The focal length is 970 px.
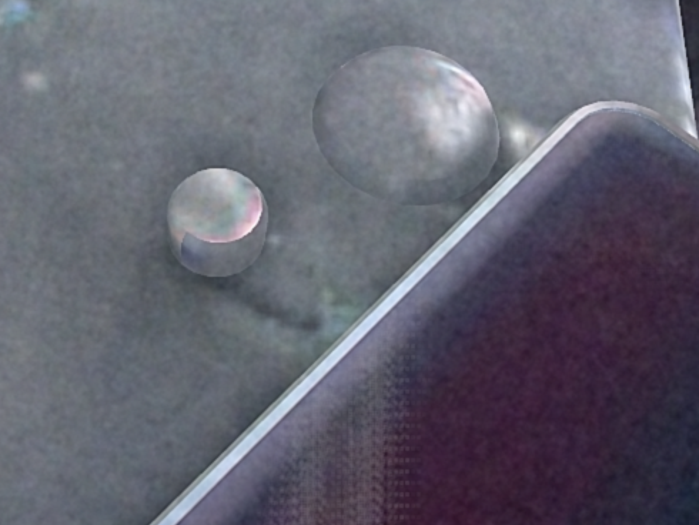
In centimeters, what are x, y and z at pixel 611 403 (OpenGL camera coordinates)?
(2.7, -1.4, -10.6)

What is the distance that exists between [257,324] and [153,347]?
0.013 meters

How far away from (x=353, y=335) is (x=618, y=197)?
0.125 feet

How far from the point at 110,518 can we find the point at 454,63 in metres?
0.077

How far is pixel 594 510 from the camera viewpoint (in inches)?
3.95

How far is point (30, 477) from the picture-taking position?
10.7 cm

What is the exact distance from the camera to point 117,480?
0.355ft

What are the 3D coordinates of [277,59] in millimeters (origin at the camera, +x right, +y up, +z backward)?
(-11, 30, -140)

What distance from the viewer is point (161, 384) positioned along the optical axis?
114mm

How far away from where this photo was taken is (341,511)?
0.096m

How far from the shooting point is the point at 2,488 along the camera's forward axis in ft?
0.346

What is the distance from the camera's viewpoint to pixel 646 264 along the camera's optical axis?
11.5cm

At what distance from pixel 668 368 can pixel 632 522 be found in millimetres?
18

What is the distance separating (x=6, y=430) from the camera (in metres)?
0.109

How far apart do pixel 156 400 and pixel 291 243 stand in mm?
27

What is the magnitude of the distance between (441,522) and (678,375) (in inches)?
1.24

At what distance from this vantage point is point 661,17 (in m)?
0.155

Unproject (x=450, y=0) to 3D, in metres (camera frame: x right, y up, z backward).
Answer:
(0.016, 0.041, -0.150)
